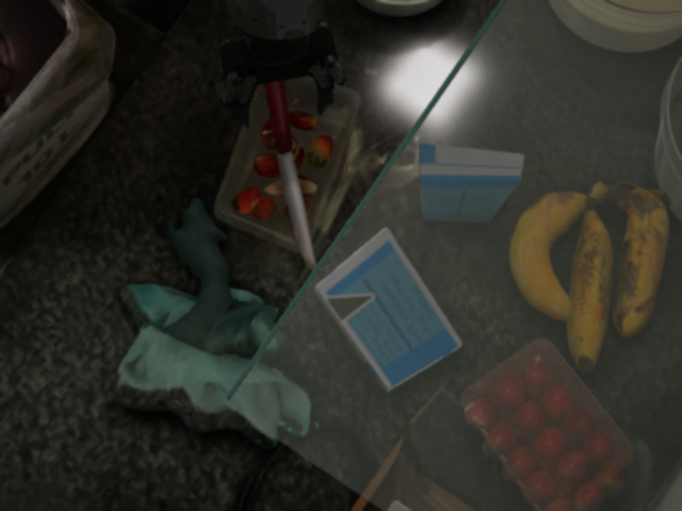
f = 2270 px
Operator: Range to the orange-red oval fruit at pixel (319,147)? Round it.
Robot: 1.9m or so.
Operator: Range to the red handled knife at pixel (282,142)? Round it.
Robot: It's roughly 1.9m from the lens.
Operator: What is the distance between the camera and the green cloth at pixel (195,372)? Round it.
Robot: Its depth is about 1.9m.
Operator: Compute the depth of point (273,37) in camera coordinates. Round it.
Robot: Roughly 1.7m.
Operator: Judging from the image, how far is the green cloth at pixel (195,372) from point (114,460)? Round it.
Robot: Around 0.1m.
